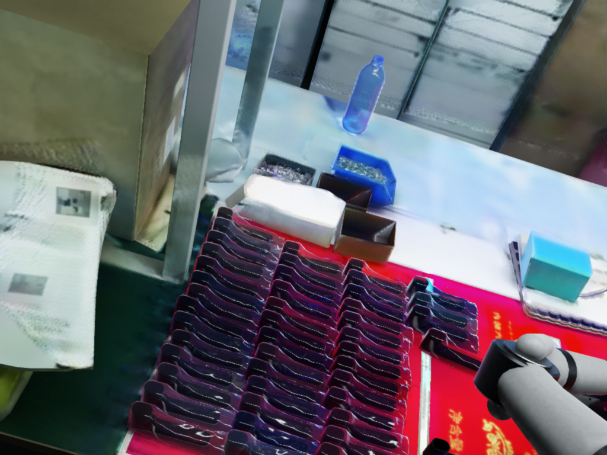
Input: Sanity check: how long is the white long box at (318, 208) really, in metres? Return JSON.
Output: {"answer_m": 0.24}
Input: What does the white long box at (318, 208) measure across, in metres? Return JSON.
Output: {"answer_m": 0.12}
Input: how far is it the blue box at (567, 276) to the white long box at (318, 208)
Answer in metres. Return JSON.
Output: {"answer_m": 0.60}
